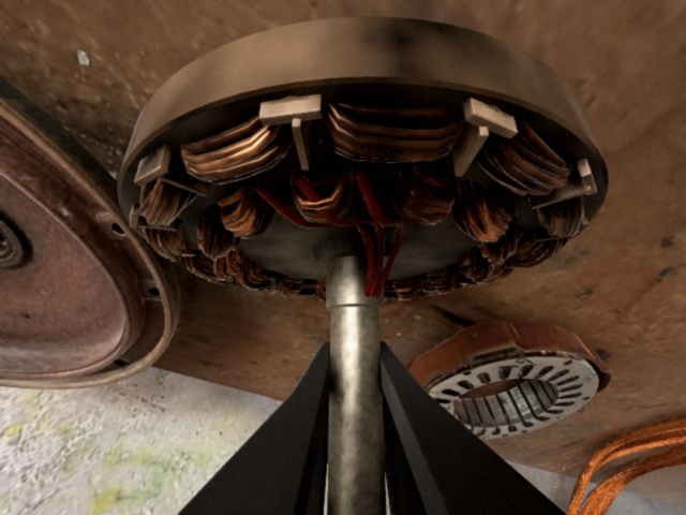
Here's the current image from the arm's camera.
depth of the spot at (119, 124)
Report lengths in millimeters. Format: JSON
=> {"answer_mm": 118}
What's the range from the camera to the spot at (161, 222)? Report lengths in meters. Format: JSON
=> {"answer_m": 0.066}
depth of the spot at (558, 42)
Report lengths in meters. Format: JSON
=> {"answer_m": 0.095}
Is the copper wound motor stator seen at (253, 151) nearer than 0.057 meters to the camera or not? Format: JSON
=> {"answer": true}
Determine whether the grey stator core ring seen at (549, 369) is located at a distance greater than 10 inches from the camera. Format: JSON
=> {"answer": false}
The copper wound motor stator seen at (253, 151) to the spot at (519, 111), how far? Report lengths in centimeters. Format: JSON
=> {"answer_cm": 4.1}
